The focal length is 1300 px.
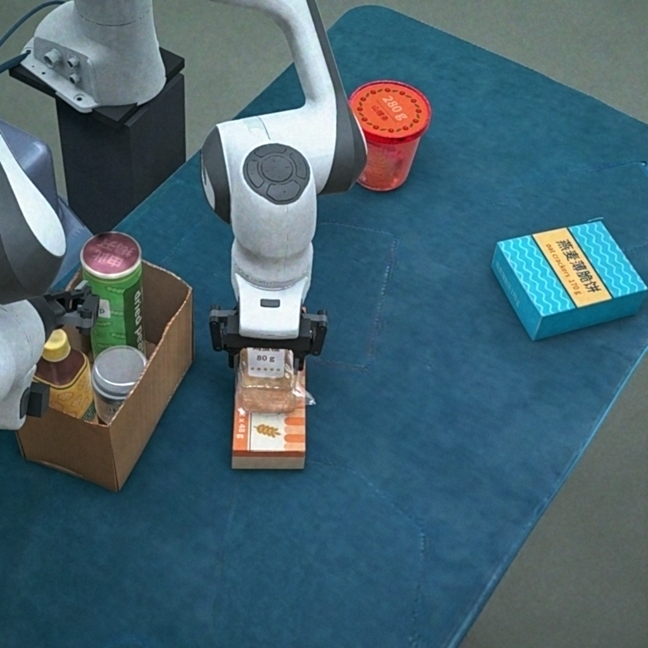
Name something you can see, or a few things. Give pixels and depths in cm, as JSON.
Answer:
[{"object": "blue cracker box", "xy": [548, 299], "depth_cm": 169.3}]

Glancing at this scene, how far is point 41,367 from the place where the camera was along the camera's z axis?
1.426 meters

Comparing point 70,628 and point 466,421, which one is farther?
point 466,421

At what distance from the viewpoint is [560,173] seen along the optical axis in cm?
191.4

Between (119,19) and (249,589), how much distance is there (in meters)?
0.828

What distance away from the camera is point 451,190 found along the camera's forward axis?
1878mm

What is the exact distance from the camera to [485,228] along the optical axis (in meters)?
1.836

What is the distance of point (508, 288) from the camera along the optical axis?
1.749 meters

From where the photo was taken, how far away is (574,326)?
5.656 feet

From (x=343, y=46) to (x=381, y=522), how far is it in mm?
854

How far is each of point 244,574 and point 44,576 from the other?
8.82 inches

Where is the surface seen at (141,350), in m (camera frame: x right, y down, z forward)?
(-0.225, 0.033, 1.605)

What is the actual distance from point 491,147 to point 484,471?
1.862 feet

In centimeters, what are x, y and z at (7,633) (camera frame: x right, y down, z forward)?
(-34.4, 33.7, 141.6)

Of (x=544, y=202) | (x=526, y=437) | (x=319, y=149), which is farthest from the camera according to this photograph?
(x=544, y=202)

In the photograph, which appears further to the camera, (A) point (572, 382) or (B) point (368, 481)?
(A) point (572, 382)

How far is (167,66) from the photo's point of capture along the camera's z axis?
77.86 inches

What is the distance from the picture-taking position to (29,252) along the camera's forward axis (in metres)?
1.034
